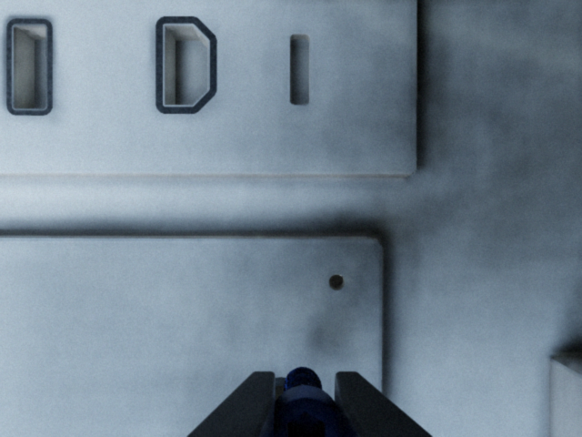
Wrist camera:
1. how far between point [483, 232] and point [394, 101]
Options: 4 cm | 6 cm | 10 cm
4 cm
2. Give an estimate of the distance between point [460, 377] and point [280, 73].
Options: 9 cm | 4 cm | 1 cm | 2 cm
9 cm
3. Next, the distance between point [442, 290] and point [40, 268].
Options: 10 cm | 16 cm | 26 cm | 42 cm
10 cm
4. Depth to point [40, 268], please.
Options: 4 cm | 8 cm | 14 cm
14 cm
